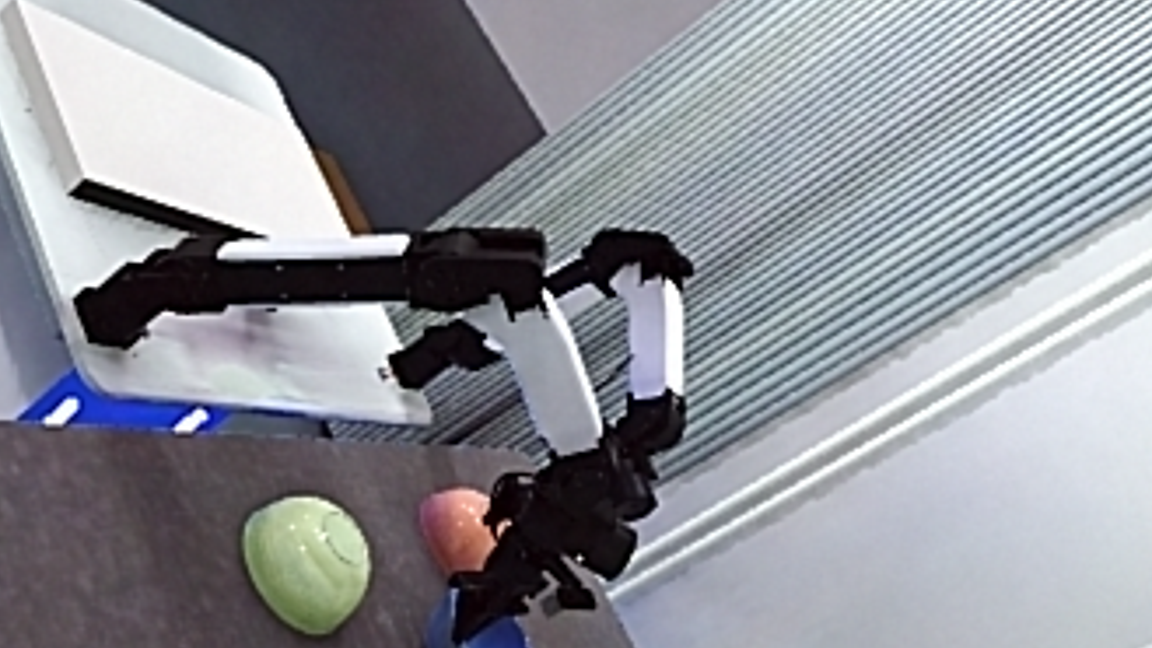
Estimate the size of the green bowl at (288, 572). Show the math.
Actual size ~ 13.9 cm
Edge pixels: (257, 511), (353, 607)
Apparent size = sqrt((353 - 257)**2 + (607 - 511)**2) = 136 px
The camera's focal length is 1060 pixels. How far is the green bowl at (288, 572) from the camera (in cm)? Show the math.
Depth = focal length * actual size / apparent size = 1060 * 13.9 / 136 = 108.3 cm
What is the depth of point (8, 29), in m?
1.248
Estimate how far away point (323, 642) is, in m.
1.091
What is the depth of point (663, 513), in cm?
241.7
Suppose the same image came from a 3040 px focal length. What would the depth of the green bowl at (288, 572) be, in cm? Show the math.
Depth = focal length * actual size / apparent size = 3040 * 13.9 / 136 = 310.7 cm
